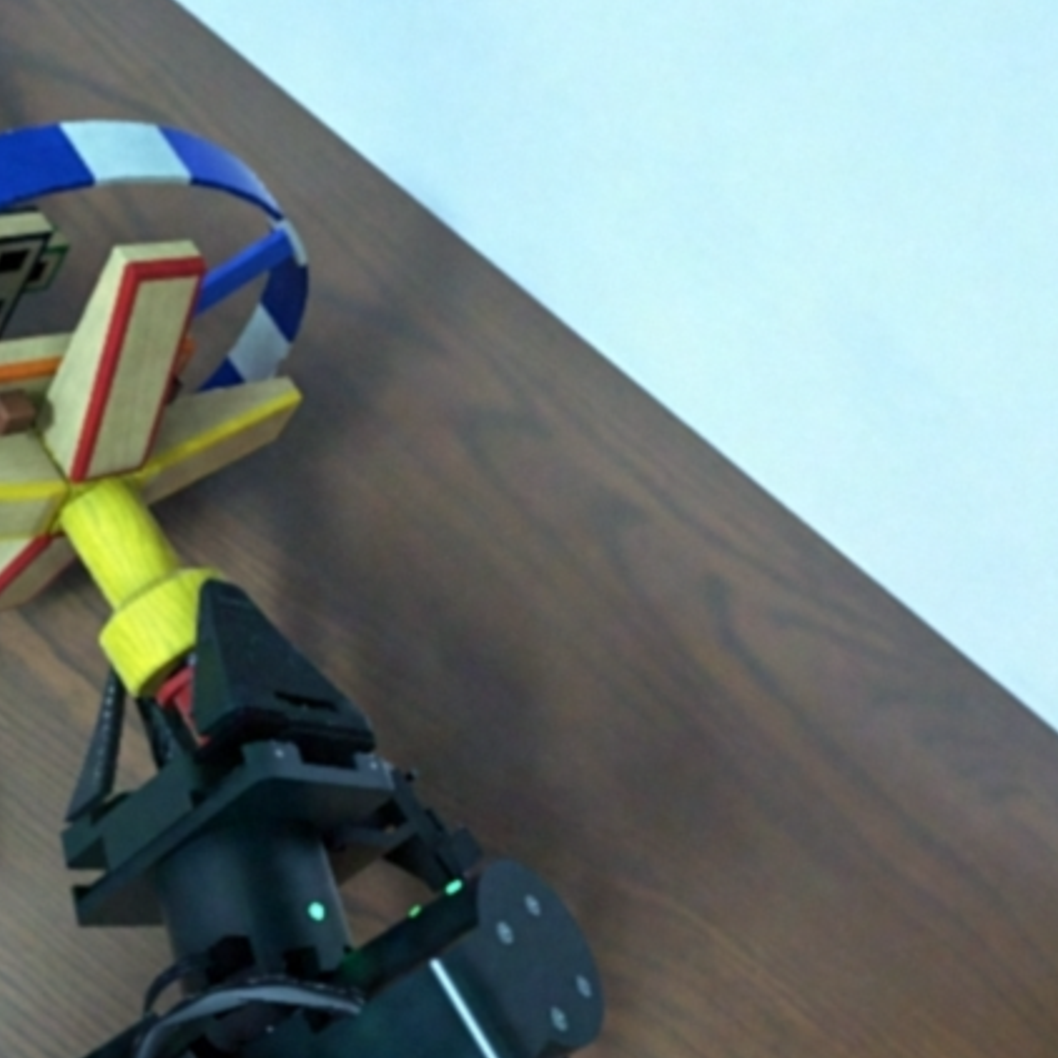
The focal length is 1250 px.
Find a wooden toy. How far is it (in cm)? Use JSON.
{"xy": [131, 540], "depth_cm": 47.4}
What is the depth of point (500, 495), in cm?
69.0
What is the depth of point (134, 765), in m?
0.584
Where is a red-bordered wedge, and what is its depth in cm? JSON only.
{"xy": [101, 402], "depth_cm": 44.5}
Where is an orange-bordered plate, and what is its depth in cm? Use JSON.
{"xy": [28, 367], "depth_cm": 44.9}
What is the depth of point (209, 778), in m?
0.411
